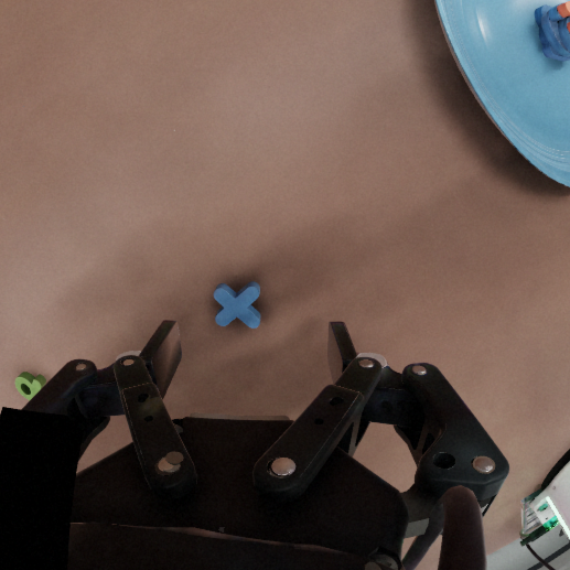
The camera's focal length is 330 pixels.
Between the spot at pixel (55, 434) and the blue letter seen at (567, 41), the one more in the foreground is the spot at pixel (55, 434).
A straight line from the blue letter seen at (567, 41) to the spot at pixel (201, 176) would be 22.9 cm long.
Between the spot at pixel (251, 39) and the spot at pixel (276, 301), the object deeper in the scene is the spot at pixel (276, 301).
